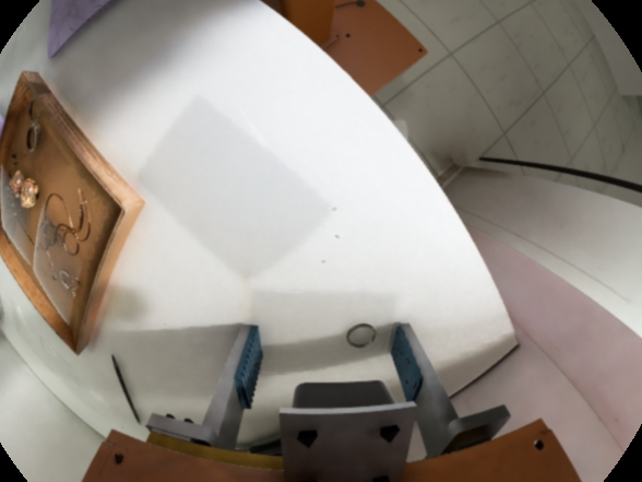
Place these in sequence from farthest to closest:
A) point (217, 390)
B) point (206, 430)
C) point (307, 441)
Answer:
point (217, 390)
point (206, 430)
point (307, 441)

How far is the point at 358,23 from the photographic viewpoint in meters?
0.56

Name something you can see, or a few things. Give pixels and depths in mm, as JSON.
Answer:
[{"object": "clear bag", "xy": [57, 281], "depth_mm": 112}]

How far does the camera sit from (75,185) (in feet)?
0.33

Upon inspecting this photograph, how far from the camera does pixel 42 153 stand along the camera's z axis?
0.299ft

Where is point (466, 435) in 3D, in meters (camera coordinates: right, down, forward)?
(0.053, 0.069, 0.062)

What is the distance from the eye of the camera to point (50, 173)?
0.10 metres

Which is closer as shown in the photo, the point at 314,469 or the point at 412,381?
the point at 314,469

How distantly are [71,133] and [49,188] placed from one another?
0.05 m

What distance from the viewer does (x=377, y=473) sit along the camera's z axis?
3.9cm

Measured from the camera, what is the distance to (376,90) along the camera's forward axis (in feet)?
2.07

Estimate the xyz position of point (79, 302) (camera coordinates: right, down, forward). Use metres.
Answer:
(-0.183, 0.045, 0.127)

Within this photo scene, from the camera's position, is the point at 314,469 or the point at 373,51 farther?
the point at 373,51

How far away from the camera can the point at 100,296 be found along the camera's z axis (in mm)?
124

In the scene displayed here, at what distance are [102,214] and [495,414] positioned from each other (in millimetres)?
212

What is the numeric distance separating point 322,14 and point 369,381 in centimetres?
63.4

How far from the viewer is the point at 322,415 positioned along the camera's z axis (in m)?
0.04

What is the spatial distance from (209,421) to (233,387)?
20 millimetres
